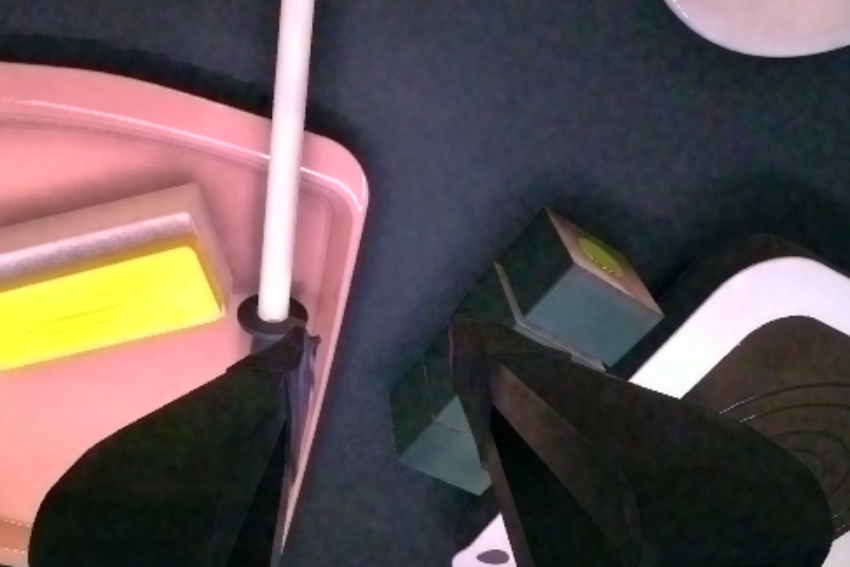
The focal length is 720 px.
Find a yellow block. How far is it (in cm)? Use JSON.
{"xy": [82, 321], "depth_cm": 21.2}
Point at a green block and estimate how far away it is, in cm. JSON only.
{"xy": [575, 300], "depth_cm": 20.7}
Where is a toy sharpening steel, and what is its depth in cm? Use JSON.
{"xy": [273, 311], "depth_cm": 23.0}
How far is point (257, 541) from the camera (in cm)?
11.7
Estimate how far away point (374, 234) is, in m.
0.234
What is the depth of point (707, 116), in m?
0.210
